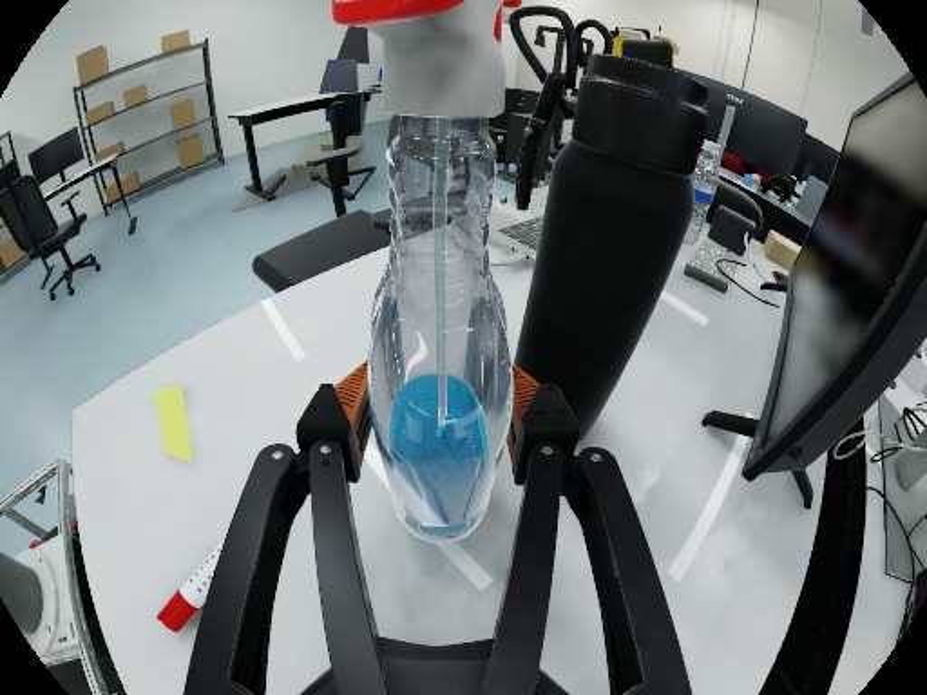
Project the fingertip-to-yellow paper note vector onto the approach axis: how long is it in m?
0.039 m
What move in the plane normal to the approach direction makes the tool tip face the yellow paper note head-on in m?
left 0.256 m and down 0.066 m
